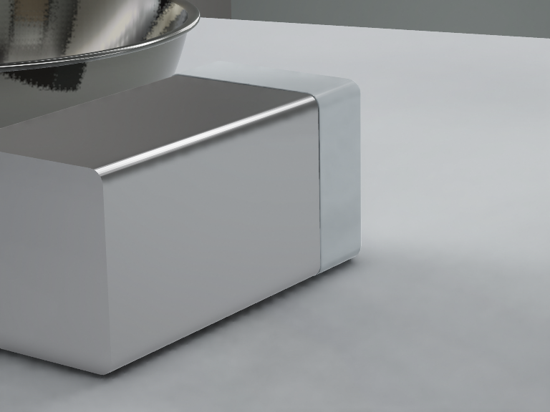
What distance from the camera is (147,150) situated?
0.527 meters

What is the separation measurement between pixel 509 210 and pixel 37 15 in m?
0.228

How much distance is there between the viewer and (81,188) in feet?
1.685

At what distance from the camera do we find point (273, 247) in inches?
22.78

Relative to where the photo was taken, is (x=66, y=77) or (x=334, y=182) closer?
(x=334, y=182)

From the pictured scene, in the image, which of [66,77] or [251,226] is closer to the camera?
[251,226]

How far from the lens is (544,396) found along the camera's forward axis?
0.508 metres

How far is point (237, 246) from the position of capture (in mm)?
563

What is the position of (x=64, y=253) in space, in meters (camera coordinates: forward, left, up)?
(0.523, 0.057, -0.013)

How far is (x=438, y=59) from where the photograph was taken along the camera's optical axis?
2.994ft

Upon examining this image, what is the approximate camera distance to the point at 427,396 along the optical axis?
1.671 feet

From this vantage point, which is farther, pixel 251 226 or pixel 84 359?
pixel 251 226

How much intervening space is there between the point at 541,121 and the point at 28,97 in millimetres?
243

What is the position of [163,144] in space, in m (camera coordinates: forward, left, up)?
(0.533, 0.031, 0.017)

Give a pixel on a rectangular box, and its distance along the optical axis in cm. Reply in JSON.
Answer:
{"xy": [339, 175], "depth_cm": 60.2}

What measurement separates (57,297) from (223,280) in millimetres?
54

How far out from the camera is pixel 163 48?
0.679 metres

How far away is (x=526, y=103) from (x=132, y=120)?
0.303 metres
